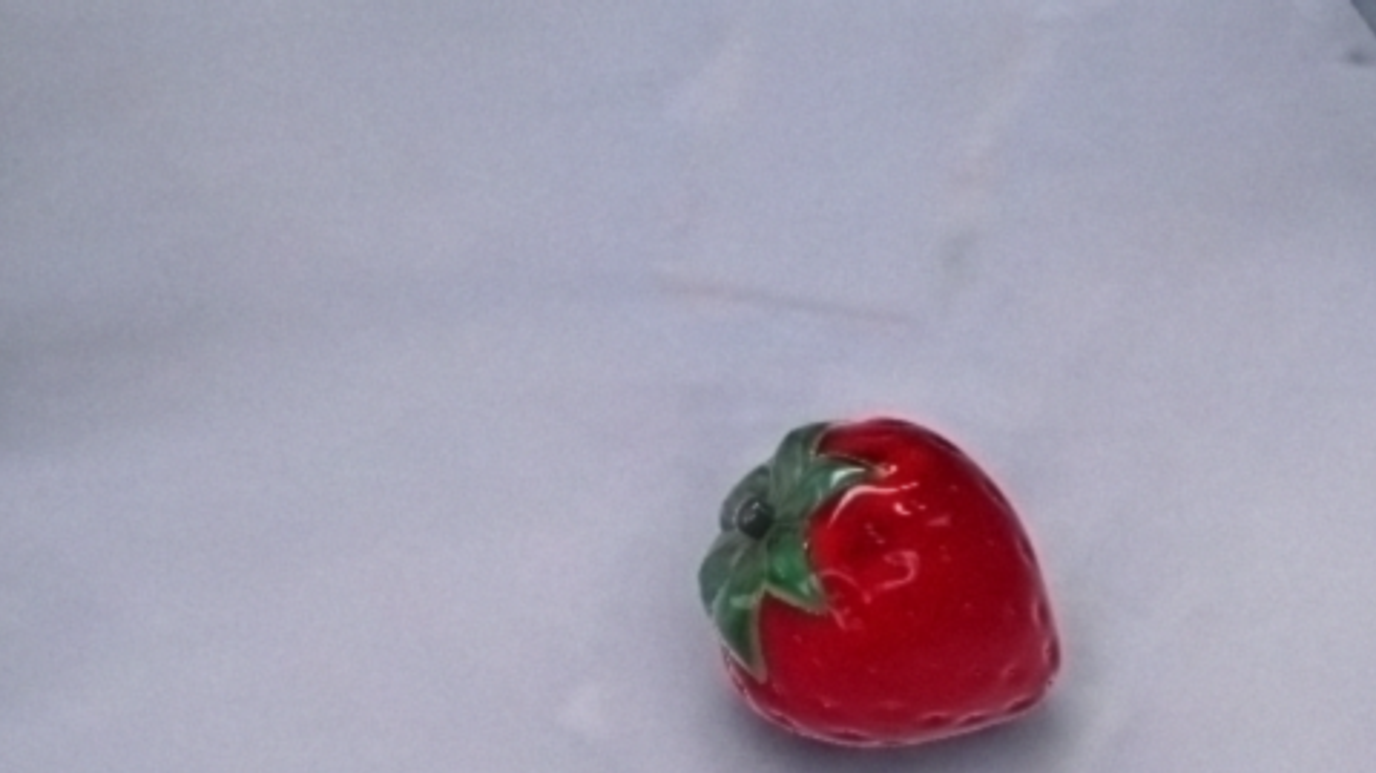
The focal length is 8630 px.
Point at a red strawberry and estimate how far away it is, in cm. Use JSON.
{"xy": [877, 590], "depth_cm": 105.9}
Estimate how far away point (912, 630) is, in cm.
106.1
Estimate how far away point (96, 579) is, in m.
1.099
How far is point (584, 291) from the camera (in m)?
1.153
